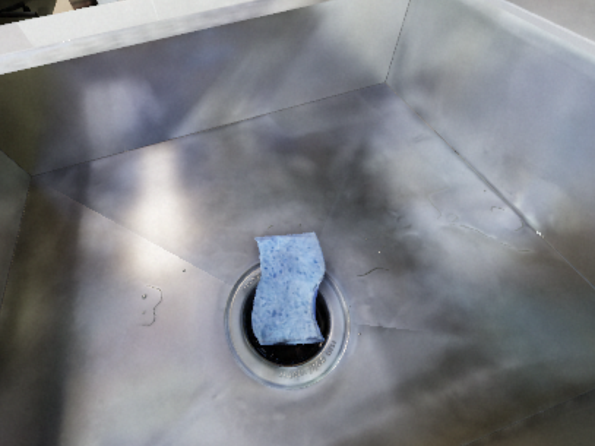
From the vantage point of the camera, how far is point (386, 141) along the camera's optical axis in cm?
41.0

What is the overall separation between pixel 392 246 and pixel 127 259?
0.978 ft

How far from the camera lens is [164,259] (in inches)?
12.42

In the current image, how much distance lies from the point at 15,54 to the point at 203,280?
0.30 meters

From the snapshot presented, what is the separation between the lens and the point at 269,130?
1.353 feet

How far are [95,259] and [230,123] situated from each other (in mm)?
257

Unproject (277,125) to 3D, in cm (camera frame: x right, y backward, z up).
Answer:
(-3.5, -41.8, 15.3)

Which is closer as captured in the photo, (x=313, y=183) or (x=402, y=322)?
(x=402, y=322)

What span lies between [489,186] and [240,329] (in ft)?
1.08

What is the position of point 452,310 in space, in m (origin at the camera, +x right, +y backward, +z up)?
(0.142, -0.304, -0.078)

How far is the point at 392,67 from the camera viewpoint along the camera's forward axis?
0.44 meters

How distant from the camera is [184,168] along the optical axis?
374 mm

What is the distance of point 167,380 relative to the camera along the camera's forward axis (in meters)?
0.26

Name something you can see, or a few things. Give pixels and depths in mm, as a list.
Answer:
- blue sponge (298, 271): 298 mm

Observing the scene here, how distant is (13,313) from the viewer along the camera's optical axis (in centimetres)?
26.8

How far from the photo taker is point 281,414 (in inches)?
10.11

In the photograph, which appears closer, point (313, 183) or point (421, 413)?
point (421, 413)

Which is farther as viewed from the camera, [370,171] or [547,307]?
[370,171]
